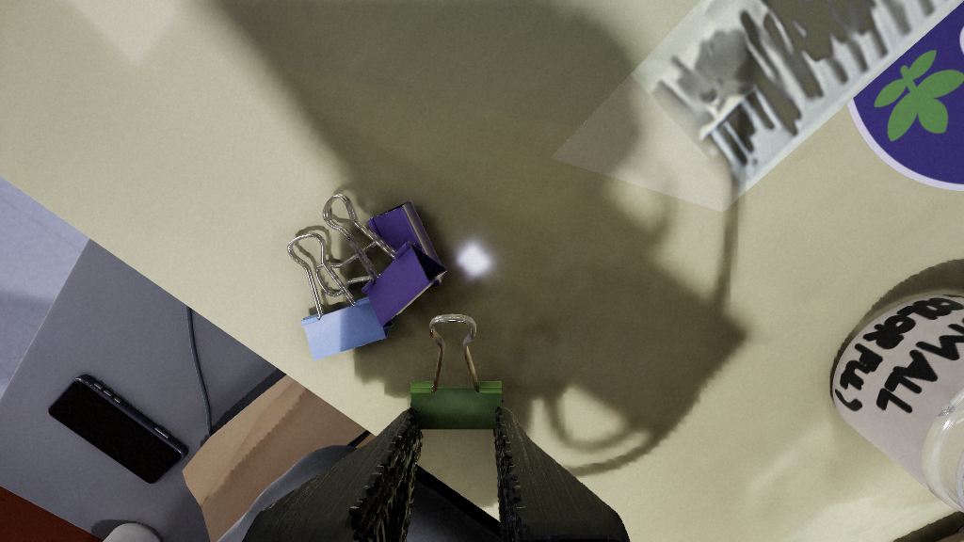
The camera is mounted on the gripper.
gripper aim correction toward the blue clip at (328,342) (millimeters): left by 53 and up by 23
gripper aim correction toward the purple clip at (403,270) (millimeters): left by 19 and up by 57
fingertips to the purple clip at (403,270) along approach axis (millimeters): 10
depth reading for the blue clip at (328,342) (millimeters): 168
